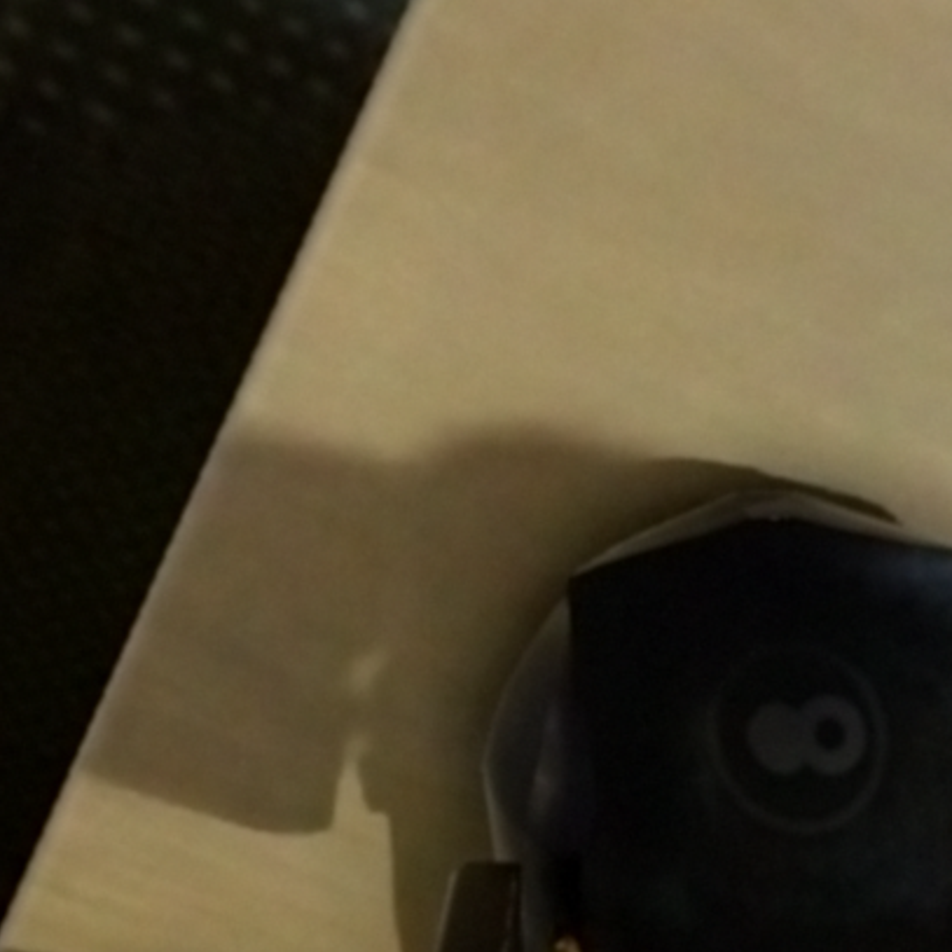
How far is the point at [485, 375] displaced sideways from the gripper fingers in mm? left 42 millimetres
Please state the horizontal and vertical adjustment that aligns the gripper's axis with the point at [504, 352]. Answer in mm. left 40 millimetres and up 63 millimetres
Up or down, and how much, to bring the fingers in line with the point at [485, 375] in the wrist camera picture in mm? up 61 millimetres
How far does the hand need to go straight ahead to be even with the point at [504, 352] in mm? 7 millimetres
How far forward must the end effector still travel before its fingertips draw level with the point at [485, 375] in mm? 8 millimetres
